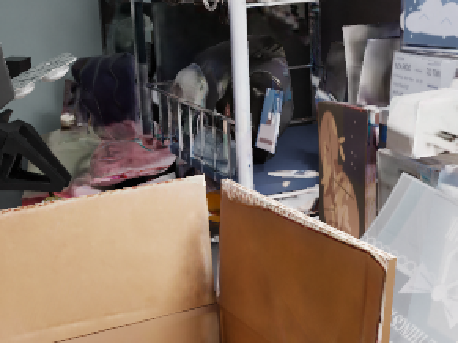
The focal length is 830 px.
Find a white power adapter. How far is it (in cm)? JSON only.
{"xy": [414, 123], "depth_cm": 57.6}
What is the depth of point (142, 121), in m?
1.09
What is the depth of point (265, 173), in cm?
82.3
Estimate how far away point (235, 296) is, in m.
0.40
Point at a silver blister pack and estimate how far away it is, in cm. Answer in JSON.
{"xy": [21, 82], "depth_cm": 43.3}
